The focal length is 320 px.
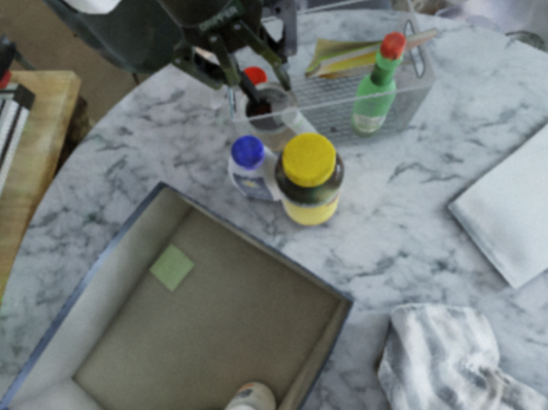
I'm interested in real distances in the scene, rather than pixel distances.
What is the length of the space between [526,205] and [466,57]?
0.851ft

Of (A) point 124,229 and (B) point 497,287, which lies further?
(B) point 497,287

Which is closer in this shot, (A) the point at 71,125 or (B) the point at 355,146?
(B) the point at 355,146

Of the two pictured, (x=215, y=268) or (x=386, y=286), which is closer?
(x=386, y=286)

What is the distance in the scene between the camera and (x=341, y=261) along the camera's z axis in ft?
1.484

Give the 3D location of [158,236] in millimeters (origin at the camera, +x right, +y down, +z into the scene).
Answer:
(-168, 46, 463)

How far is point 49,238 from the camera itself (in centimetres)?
51.4

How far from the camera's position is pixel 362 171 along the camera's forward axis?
1.590 ft

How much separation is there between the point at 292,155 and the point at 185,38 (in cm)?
15.2

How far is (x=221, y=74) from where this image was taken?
34.8 centimetres

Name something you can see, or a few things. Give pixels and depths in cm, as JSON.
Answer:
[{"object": "box", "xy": [194, 333], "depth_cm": 44.6}, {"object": "book", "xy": [330, 57], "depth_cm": 36.7}, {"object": "sticky note", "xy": [172, 274], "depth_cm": 47.0}, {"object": "white folded sheet", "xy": [512, 215], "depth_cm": 42.8}]

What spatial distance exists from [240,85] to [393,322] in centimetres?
34.1

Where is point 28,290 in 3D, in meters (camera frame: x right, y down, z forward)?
(-0.384, 0.134, 0.495)

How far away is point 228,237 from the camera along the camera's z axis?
477 mm

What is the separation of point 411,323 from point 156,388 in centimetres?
35.0

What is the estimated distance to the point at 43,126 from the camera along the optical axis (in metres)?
0.616

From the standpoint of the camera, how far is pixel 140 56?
3.142 feet

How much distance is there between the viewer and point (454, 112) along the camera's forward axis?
0.493m
